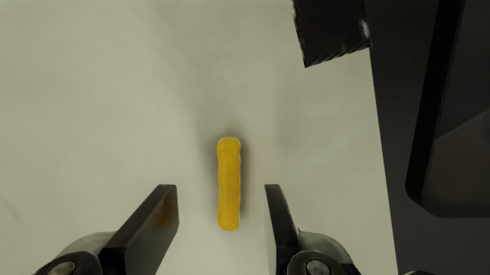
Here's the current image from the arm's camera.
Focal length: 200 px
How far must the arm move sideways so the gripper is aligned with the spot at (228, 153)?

For the spot at (228, 153): 0.3 centimeters to the right.

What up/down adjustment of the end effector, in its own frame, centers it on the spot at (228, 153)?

Target offset 1.7 centimeters up.

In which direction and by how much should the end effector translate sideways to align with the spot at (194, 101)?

Looks like 1.6 centimeters to the left.

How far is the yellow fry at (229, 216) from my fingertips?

I estimate 2.6 centimeters.

